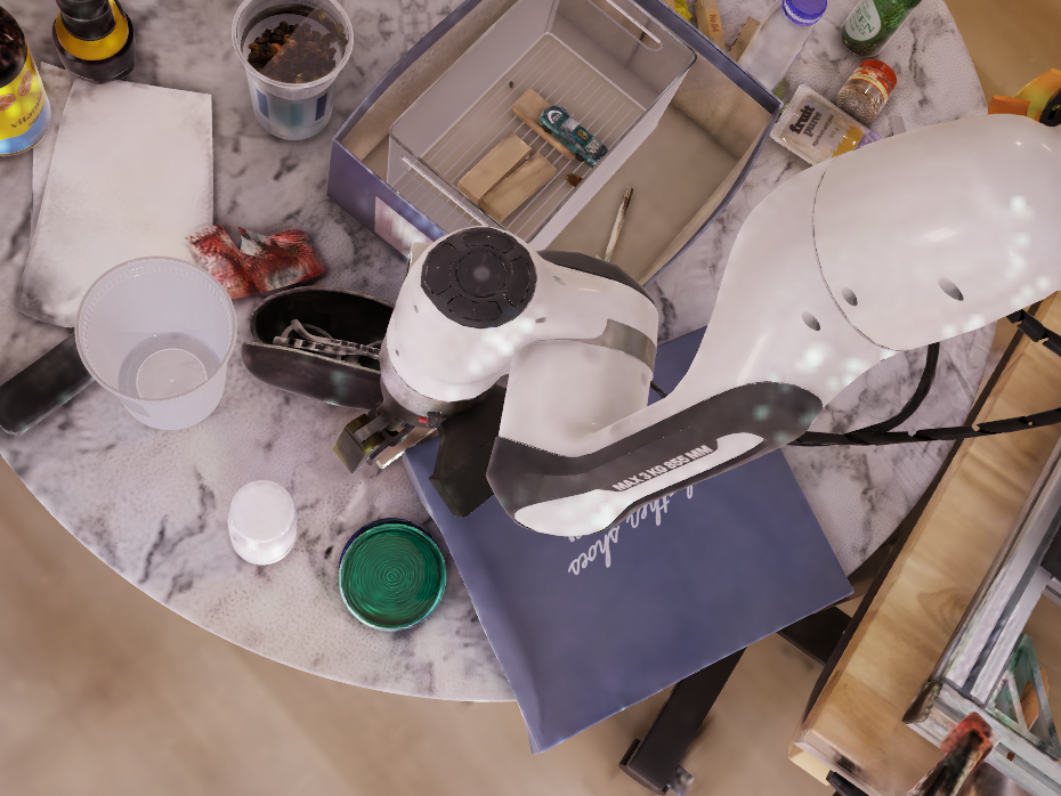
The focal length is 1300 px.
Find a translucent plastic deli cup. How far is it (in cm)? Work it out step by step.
Position in the image: (173, 311)
Endpoints: (100, 276), (222, 394)
Size in pixels = sqrt((222 - 100)^2 + (394 - 276)^2) = 170 px
Physical size: about 13.7 cm
Distance from the camera = focal length * physical size / size in pixels = 1300 * 13.7 / 170 = 104.8 cm
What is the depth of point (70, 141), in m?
1.141
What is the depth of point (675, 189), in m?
1.255
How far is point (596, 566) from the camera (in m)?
1.100
